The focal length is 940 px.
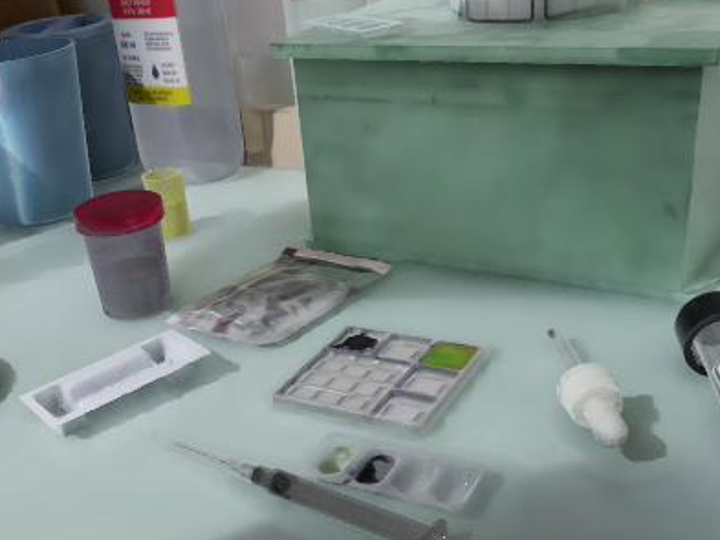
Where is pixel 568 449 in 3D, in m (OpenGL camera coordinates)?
(0.080, -0.069, -0.359)

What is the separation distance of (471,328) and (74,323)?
0.215 metres

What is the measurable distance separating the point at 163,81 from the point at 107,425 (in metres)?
0.340

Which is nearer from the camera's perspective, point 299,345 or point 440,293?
point 299,345

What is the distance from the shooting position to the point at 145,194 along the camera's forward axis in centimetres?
50.6

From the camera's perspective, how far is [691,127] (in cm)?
42.9

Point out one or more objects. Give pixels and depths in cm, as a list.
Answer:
- white plastic tray (141, 368): 43.4 cm
- small blister tray (336, 465): 35.3 cm
- mint green box (424, 134): 50.0 cm
- blue container (32, 174): 63.8 cm
- silver foil pouch (316, 290): 50.3 cm
- clear square palette tray (358, 387): 41.3 cm

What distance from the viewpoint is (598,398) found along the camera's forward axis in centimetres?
35.6

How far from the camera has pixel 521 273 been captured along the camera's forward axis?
502mm

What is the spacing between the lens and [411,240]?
0.530m

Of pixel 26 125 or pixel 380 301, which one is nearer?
pixel 380 301

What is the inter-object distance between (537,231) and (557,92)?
0.071 metres

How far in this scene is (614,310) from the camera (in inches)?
18.25

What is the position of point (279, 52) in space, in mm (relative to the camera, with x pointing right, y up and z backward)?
(-44, 116, -517)

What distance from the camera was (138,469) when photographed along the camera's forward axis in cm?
36.9

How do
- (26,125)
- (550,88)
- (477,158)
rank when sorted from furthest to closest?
(26,125) → (477,158) → (550,88)

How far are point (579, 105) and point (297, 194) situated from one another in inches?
10.35

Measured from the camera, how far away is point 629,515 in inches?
12.63
